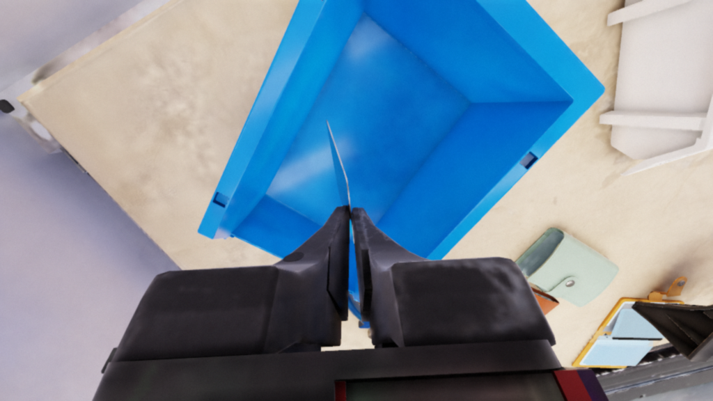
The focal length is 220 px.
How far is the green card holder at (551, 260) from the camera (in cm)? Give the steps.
Physical span ~ 10.9 cm
Opposite edges: (530, 246), (603, 291)
Span in pixels = sqrt((603 - 530)**2 + (291 - 246)**2) = 86 px
Depth = focal length * physical span / span in pixels = 220 * 10.9 / 86 = 27.9 cm
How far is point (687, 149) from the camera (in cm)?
17.3
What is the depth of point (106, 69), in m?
0.200
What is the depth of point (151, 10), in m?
0.196
